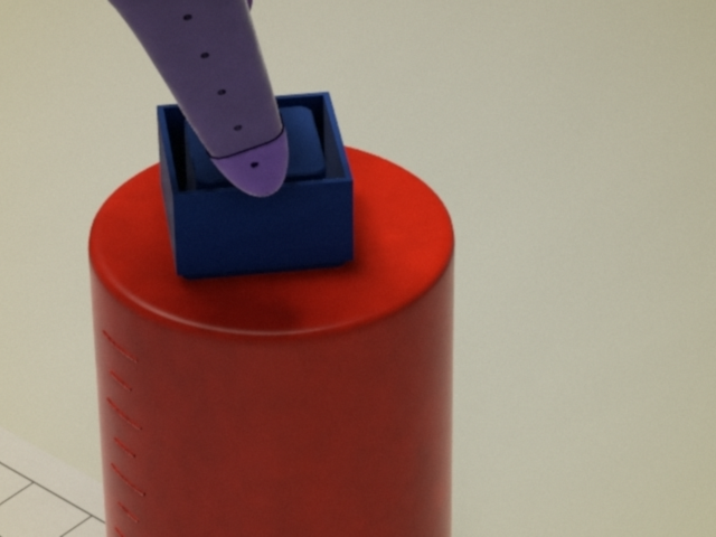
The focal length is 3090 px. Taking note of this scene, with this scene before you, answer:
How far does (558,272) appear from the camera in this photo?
0.718m

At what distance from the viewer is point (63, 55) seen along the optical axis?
0.803 meters

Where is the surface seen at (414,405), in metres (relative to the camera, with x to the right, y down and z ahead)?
(0.010, 0.025, 0.556)

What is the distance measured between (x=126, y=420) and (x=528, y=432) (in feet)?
0.444

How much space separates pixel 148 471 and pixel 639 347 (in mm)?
168

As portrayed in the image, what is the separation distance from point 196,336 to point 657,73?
284mm

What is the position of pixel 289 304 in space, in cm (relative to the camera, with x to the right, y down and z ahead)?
(-1.2, 0.6, 54.0)

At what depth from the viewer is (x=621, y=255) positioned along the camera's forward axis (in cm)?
72.4

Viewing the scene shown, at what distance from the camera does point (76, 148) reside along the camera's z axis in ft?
2.512

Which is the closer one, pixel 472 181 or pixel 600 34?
pixel 472 181

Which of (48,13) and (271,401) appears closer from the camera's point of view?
(271,401)

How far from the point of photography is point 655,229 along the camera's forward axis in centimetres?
73.2

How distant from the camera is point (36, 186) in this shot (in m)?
0.751

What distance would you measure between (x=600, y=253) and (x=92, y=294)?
196 mm

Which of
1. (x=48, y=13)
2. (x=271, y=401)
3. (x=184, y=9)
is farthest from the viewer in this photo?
(x=48, y=13)

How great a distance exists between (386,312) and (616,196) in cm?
21.4

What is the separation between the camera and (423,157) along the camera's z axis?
2.494 feet

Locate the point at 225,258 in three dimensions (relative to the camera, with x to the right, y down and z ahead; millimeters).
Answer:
(-23, -2, 544)

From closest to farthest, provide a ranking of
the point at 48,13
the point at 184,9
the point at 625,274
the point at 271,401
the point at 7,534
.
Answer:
the point at 184,9, the point at 271,401, the point at 7,534, the point at 625,274, the point at 48,13

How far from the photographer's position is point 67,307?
0.709 m

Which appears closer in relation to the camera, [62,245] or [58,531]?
[58,531]

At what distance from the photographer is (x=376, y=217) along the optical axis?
1.849 ft

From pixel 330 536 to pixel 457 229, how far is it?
18.5cm
